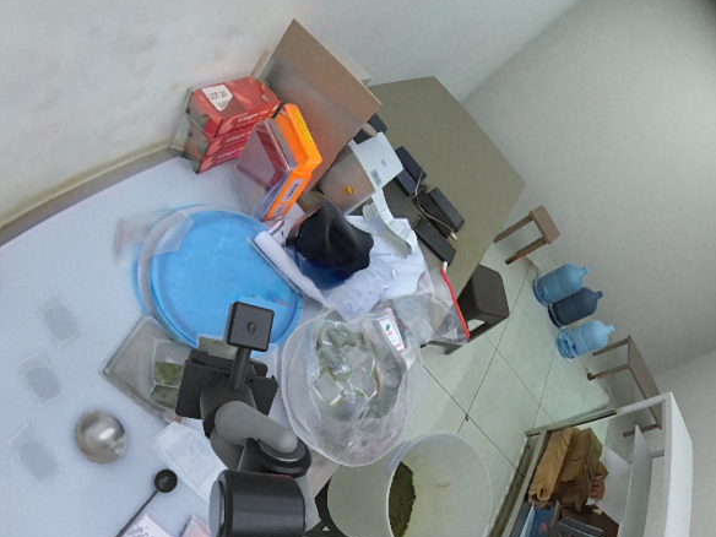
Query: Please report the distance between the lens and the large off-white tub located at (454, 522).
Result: Approximately 82.6 centimeters
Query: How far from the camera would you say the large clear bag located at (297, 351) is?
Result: Approximately 61.9 centimeters
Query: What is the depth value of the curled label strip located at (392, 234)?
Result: Approximately 105.8 centimeters
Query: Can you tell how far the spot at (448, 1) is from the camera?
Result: Approximately 111.5 centimeters
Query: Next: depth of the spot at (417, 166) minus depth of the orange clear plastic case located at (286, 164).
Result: Approximately 56.3 centimeters
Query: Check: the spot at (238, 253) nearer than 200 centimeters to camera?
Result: Yes
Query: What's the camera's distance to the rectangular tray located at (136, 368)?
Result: Approximately 57.7 centimeters
